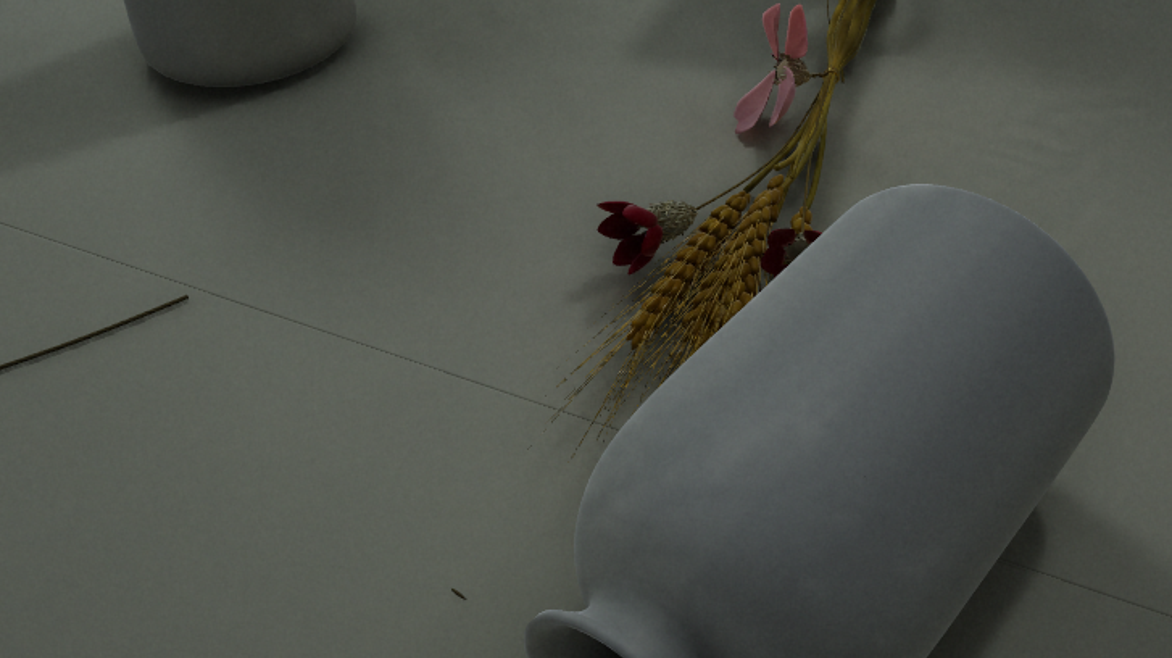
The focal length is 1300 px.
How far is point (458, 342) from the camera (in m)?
0.377
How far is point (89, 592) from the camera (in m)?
0.314
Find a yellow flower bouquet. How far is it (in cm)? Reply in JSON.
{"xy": [745, 250], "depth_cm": 36.7}
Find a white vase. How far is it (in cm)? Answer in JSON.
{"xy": [940, 342], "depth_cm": 26.4}
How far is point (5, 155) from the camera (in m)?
0.457
